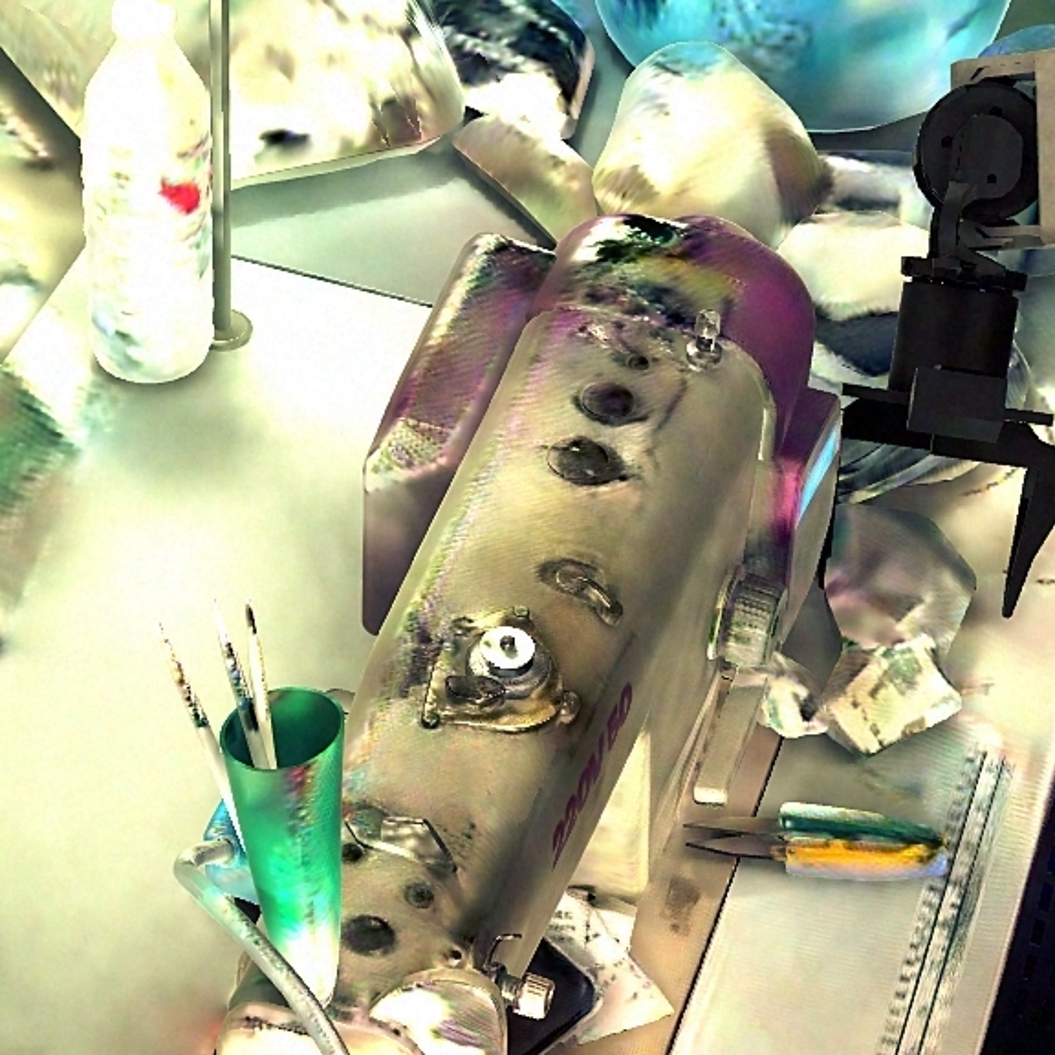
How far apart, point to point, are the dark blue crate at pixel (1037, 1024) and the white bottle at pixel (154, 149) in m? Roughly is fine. 0.7
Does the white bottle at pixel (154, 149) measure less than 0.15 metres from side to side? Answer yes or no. yes
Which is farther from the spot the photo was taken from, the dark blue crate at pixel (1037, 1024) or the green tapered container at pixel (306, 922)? dark blue crate
